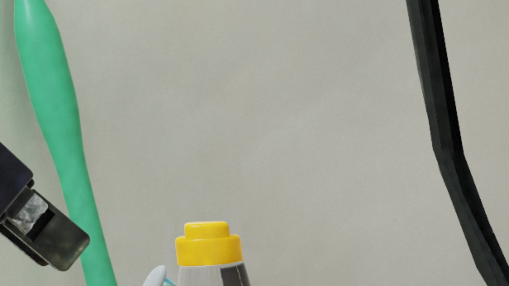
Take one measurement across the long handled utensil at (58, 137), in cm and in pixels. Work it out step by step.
Real size ~ 2.4 cm
Edge pixels: (44, 141), (81, 131)
Size in pixels = sqrt((81 - 44)**2 + (141 - 131)**2) = 38 px
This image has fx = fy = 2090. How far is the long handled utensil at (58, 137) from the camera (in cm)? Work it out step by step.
Depth = focal length * real size / size in pixels = 2090 * 2.4 / 38 = 132.0 cm
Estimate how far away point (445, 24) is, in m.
1.849
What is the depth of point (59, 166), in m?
1.309
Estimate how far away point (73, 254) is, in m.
0.979
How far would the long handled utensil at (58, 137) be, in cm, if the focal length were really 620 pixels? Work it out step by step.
Depth = focal length * real size / size in pixels = 620 * 2.4 / 38 = 39.2 cm
